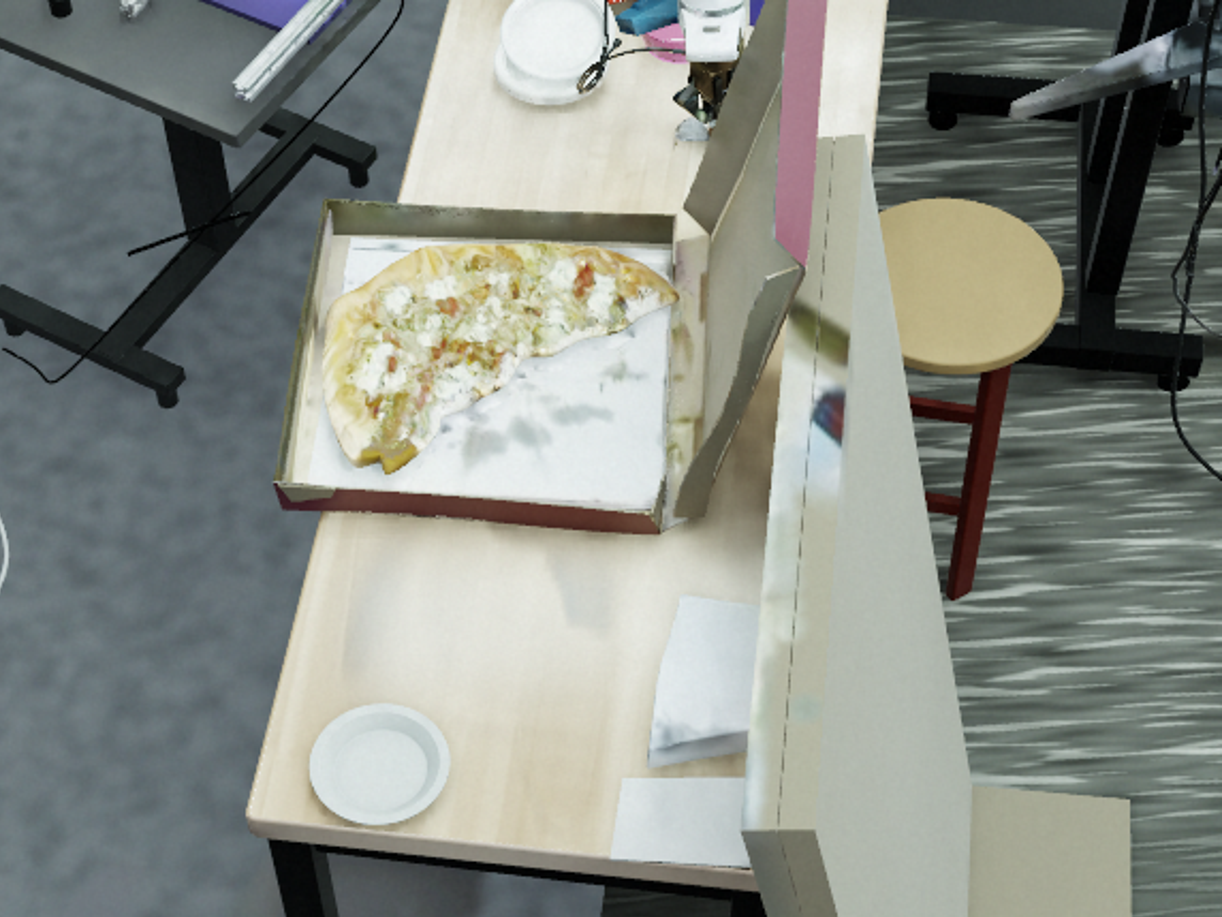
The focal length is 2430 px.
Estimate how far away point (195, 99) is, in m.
3.451
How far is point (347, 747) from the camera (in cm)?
266.6
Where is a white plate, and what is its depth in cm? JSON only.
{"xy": [349, 766], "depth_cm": 265.3}
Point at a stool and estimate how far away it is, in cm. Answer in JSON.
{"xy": [958, 289], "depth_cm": 345.7}
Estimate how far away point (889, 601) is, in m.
2.740
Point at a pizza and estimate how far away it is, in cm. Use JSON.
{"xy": [503, 315], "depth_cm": 298.8}
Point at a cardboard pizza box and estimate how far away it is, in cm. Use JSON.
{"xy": [725, 315], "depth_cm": 287.6}
